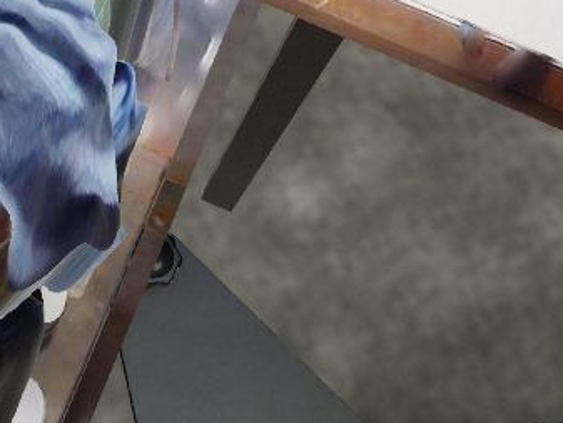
Find the depth of the spot at pixel [199, 281]. Tell me briefly.
Roughly 1.33 meters from the viewpoint.
ok so the spot at pixel [65, 405] and the spot at pixel [0, 387], which one is further away from the camera in this shot
Tell me briefly.
My answer is the spot at pixel [65, 405].
The spot at pixel [179, 346] and the spot at pixel [65, 405]: distance? Tell me briefly.
approx 0.39 meters
Give me the range from the camera to the spot at pixel [279, 363]. Tell me briefly.
1.32 meters, roughly.
checking depth order, the spot at pixel [179, 346] or the spot at pixel [189, 45] nearer the camera? Tell me briefly.
Should be the spot at pixel [189, 45].
What depth does the camera see the spot at pixel [171, 380] at? Tell me briefly.
I'd estimate 1.29 meters.
Judging from the image, how far is the spot at pixel [0, 387] from the spot at pixel [189, 45]? Tell me briefly.
Straight line: 0.56 meters.
What's the 3D distance the spot at pixel [199, 281] to the spot at pixel [171, 380]? Tell me briefly.
Approximately 0.12 meters.
